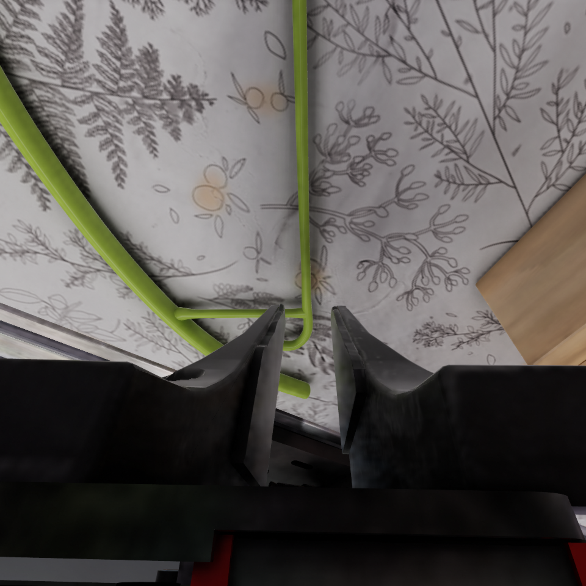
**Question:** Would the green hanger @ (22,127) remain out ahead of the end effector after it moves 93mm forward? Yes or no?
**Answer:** no

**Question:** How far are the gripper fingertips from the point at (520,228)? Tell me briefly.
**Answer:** Approximately 98mm.

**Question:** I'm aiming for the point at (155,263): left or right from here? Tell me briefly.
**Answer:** My answer: left.

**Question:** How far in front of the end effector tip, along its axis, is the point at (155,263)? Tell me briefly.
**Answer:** It's 29mm.

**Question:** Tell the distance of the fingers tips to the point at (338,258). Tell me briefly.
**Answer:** About 34mm.

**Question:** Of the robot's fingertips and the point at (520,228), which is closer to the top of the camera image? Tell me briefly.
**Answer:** The point at (520,228) is closer to the top edge than the robot's fingertips.

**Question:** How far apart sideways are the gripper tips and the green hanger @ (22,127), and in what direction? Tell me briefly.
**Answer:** Approximately 103mm left.

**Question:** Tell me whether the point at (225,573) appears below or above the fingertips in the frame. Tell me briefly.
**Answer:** In the frame, the point at (225,573) is below the fingertips.

